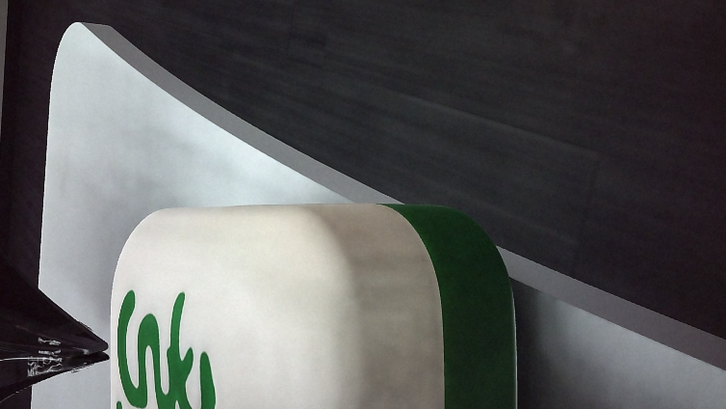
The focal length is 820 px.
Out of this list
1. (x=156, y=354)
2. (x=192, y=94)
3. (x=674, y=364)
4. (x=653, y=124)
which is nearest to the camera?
(x=674, y=364)

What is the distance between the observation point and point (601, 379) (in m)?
0.152

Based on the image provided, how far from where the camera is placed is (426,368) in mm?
139

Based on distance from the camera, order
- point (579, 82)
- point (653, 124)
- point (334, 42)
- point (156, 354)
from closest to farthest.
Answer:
point (156, 354) < point (653, 124) < point (579, 82) < point (334, 42)

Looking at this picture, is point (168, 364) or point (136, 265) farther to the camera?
point (136, 265)

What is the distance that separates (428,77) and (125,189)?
2.971 ft

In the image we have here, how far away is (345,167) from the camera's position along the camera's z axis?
1416 mm

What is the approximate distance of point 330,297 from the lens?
13.2 cm

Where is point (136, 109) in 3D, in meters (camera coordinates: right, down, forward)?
(-0.098, -0.041, 0.355)

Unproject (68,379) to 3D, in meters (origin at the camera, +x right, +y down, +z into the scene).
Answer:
(-0.158, 0.094, 0.443)

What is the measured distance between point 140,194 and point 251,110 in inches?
53.89

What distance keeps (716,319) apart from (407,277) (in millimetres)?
803

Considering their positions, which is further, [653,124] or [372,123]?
[372,123]

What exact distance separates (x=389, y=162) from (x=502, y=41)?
295mm

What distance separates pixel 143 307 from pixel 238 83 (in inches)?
63.68

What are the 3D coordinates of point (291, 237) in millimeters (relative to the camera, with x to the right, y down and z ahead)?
(-12, 6, 139)

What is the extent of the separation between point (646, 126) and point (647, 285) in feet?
0.578

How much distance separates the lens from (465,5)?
116.3 centimetres

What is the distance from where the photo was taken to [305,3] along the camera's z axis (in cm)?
152.1

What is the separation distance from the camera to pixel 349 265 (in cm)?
13.4

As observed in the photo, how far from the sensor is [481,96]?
1.136m

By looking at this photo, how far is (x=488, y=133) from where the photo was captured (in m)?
1.126

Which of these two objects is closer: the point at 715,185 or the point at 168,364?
the point at 168,364
